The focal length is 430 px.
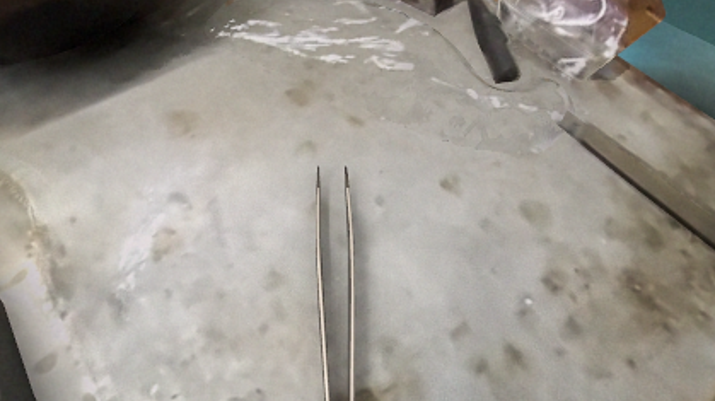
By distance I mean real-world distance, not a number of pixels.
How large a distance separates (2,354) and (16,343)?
0.01 m

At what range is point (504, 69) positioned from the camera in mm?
228

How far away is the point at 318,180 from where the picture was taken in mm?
175

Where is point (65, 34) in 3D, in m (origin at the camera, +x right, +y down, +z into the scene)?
(-0.150, -0.085, 0.202)

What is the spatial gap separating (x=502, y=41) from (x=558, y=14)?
27 mm

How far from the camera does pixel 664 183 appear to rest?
0.20m

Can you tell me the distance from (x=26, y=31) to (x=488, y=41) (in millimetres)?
231

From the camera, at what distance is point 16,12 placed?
167 mm

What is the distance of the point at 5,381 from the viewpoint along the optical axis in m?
0.12

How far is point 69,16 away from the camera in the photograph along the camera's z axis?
0.19 meters

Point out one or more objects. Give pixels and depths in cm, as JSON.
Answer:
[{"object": "clear plastic bag", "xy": [623, 0], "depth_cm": 23.4}, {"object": "clear plastic sheet", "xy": [447, 103], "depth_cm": 21.0}, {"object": "small dark pointed blade", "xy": [478, 5], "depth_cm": 25.6}]

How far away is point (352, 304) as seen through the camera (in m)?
0.14

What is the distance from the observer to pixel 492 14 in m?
0.25

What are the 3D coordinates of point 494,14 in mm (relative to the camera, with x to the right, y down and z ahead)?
(75, -105, 253)
